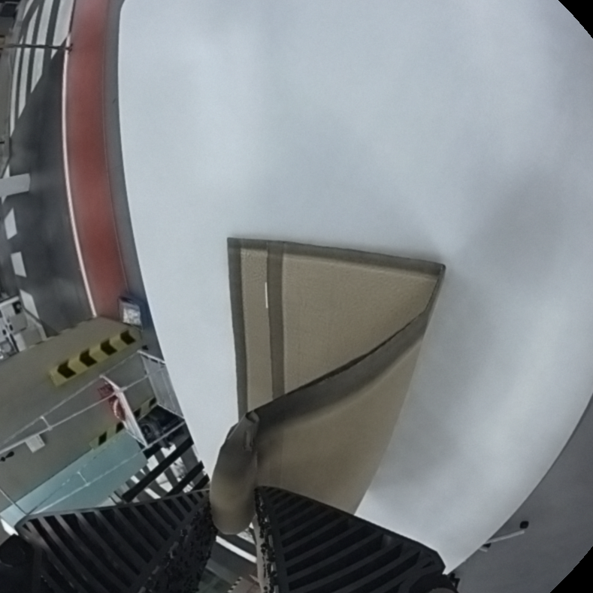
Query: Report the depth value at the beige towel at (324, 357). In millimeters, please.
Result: Its depth is about 285 mm.
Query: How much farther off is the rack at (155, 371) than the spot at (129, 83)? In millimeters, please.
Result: About 1385 mm.
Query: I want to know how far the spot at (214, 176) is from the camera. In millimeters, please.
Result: The camera is 272 mm from the spot at (214, 176).
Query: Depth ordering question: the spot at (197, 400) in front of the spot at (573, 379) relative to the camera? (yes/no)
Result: No.
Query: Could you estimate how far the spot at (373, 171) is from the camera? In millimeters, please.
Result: Maybe 210 mm.
